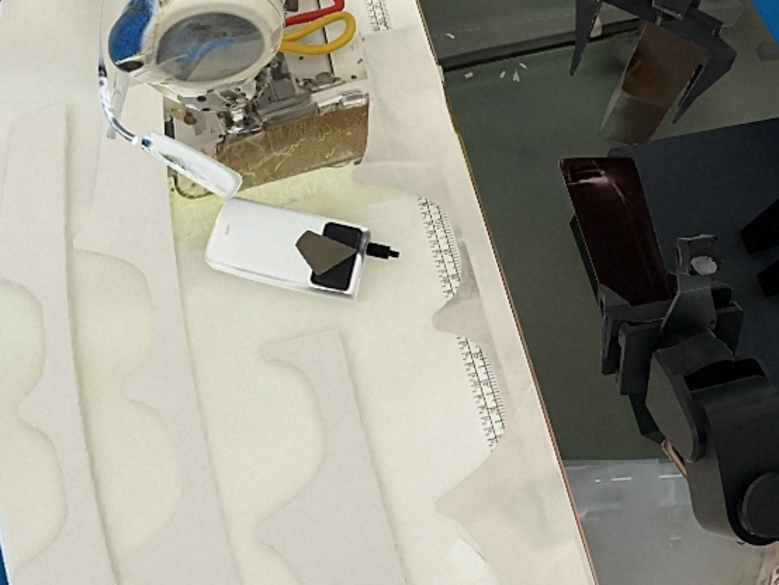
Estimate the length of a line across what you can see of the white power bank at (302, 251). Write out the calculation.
Real size ≈ 7.0 cm
Opposite edges: (294, 289), (311, 213)
Size in the image = √((311 - 294)² + (289 - 213)²) = 78 px
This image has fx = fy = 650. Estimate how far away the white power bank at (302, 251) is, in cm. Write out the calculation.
Distance = focal length × real size / size in the image = 650 × 7.0 / 78 = 58.3 cm
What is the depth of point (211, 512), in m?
0.501
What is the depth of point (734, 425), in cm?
39.2
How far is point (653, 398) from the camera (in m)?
0.463
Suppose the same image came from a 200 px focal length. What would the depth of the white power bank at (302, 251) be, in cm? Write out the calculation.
Distance = focal length × real size / size in the image = 200 × 7.0 / 78 = 17.9 cm
